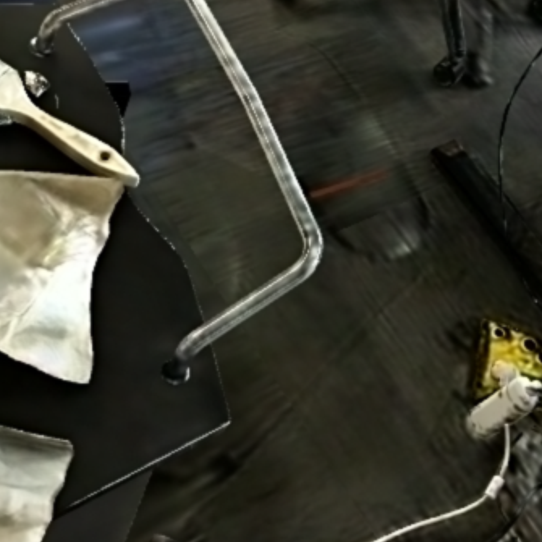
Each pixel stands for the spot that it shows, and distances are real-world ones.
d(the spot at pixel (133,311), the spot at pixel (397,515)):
0.86 meters
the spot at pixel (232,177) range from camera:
1.65 meters
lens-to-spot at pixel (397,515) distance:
1.41 meters
